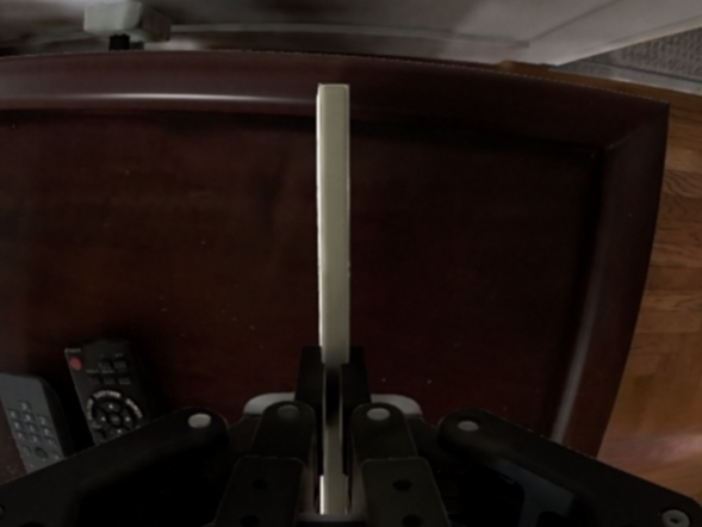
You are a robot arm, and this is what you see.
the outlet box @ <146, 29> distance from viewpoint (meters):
0.534
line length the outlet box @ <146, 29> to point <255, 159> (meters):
0.398
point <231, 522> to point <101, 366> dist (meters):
0.249
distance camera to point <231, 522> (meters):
0.066
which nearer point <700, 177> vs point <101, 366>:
point <101, 366>
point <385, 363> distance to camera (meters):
0.300
